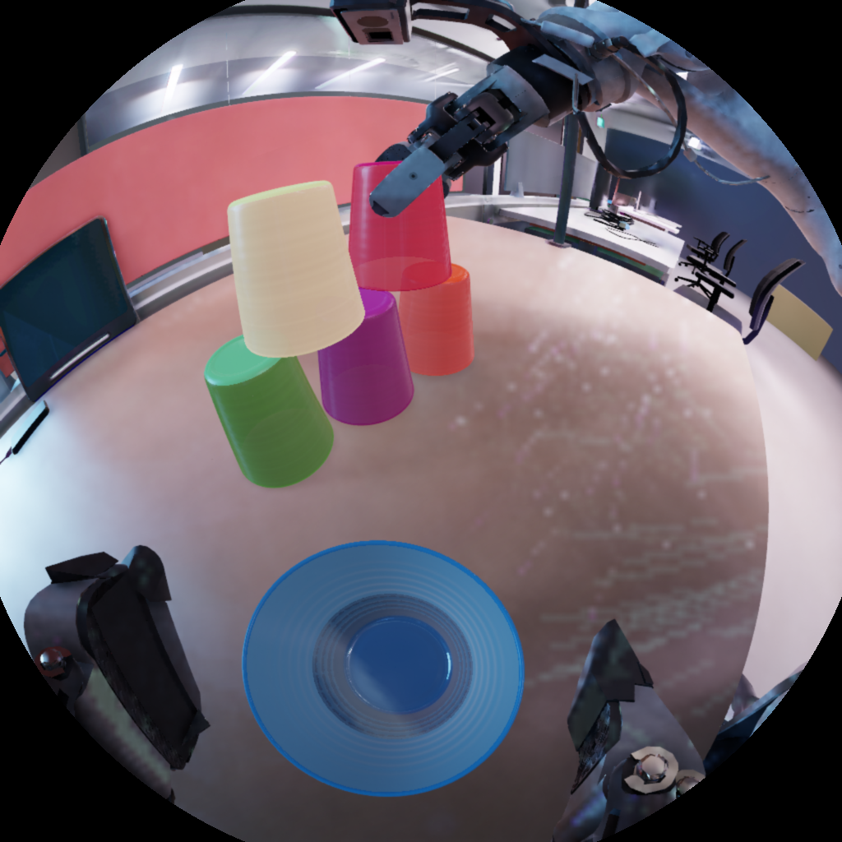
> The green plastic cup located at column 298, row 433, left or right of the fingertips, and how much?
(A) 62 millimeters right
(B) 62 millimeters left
B
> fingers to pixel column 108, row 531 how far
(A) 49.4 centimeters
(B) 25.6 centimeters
B
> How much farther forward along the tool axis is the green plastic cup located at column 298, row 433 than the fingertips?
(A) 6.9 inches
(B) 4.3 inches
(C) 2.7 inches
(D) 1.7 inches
B
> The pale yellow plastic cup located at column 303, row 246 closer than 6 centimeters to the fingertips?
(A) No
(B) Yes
A
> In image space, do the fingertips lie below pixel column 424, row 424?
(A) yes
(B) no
A
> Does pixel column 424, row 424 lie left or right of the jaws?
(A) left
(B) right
B
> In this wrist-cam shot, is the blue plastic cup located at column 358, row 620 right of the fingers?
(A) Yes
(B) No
B
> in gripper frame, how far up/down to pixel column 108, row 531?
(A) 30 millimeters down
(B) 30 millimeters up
A
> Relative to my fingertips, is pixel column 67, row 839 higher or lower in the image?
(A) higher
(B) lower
B
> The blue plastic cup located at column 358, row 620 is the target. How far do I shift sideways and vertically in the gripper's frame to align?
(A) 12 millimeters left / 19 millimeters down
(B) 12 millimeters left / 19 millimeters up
A
